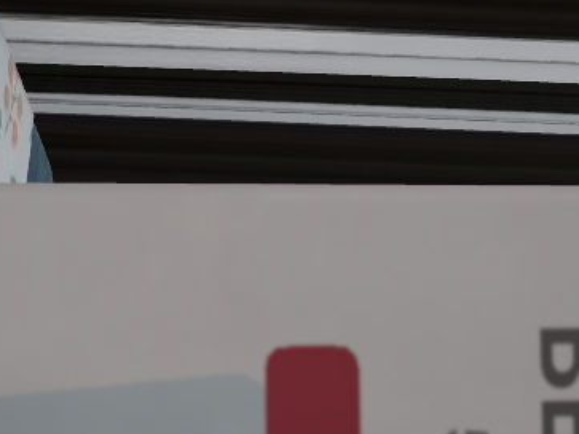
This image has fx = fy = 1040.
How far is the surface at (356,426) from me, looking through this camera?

13.2cm

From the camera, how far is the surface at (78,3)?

97.8cm

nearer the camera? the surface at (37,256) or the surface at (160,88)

The surface at (37,256)

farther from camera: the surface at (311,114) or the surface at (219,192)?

The surface at (311,114)

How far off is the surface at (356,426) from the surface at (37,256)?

4.6cm

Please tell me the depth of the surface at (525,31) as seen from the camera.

101.0cm

